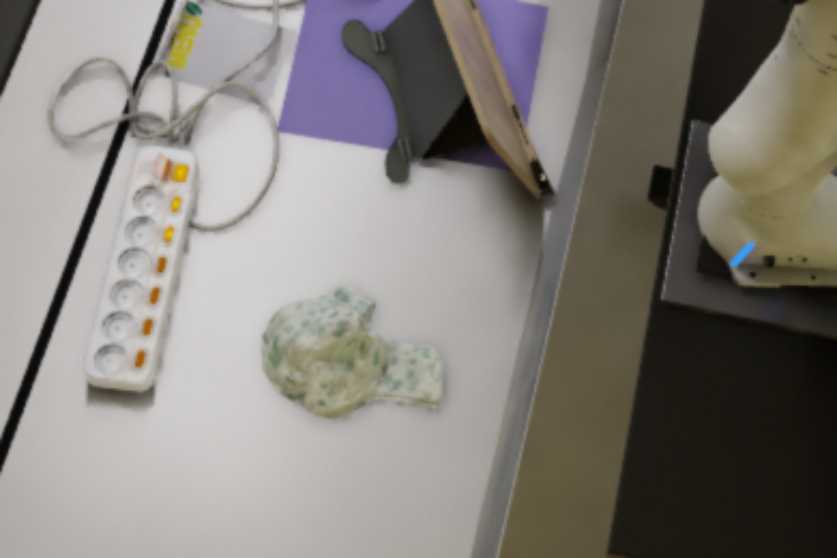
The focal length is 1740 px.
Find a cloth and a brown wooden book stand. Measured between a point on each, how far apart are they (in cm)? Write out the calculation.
Cloth: pixel (310, 350), depth ≈ 210.3 cm
Brown wooden book stand: pixel (426, 76), depth ≈ 228.1 cm
Difference in the image plane ≈ 35.1 cm
Depth difference = 228.1 − 210.3 = 17.8 cm
Total distance = √(difference in the image plane² + depth difference²) = √(35.1² + 17.8²) = 39.4 cm
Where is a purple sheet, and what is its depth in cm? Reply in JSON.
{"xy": [312, 101], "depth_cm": 232.3}
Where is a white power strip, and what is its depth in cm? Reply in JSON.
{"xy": [134, 322], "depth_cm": 212.2}
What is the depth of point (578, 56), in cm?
241.6
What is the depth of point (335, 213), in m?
2.259
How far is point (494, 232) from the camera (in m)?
2.280
